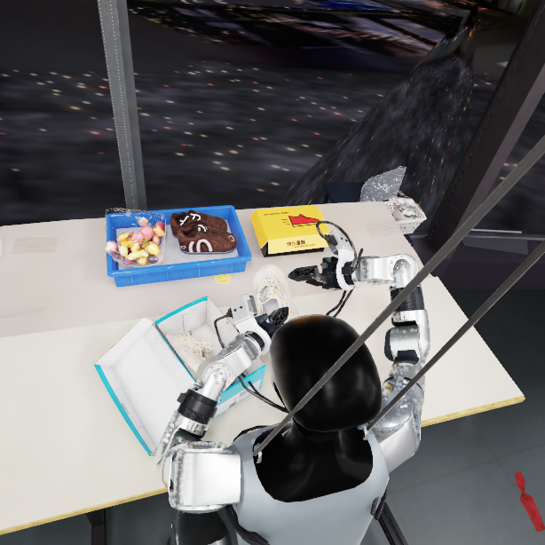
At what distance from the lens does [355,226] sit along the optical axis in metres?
1.43

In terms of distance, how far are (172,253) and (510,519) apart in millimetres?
1556

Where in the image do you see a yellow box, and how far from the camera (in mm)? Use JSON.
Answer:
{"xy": [296, 226], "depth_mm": 1266}

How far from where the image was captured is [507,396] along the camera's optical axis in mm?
1025

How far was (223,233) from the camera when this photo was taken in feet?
4.00

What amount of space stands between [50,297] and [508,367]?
6.589 ft

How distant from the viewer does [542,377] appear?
2.04 meters

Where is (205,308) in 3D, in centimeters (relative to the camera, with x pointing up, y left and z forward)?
(-8.5, 16.0, 103.0)

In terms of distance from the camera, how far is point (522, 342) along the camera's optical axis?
2185mm

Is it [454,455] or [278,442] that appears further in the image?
[454,455]

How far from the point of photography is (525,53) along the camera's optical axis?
1.62 metres

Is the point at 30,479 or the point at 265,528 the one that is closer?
the point at 265,528

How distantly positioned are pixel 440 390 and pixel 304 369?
71.6 cm

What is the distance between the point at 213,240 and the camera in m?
1.19

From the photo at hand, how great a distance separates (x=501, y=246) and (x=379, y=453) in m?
2.19

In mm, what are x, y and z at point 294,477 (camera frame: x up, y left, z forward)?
(-244, -27, 515)

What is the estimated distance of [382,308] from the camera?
117.9 centimetres

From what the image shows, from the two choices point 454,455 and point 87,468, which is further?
point 454,455
